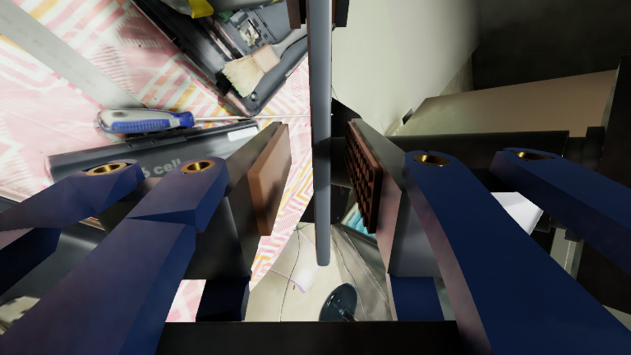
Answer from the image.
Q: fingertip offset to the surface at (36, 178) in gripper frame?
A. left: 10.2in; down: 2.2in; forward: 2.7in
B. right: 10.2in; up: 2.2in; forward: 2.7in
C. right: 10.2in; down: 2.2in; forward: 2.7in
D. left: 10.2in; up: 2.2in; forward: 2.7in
A.
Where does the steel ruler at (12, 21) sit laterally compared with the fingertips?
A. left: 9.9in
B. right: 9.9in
A.
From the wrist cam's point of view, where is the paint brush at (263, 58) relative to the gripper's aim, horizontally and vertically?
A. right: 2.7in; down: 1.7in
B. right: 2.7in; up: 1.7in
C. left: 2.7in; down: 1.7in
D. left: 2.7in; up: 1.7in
D.
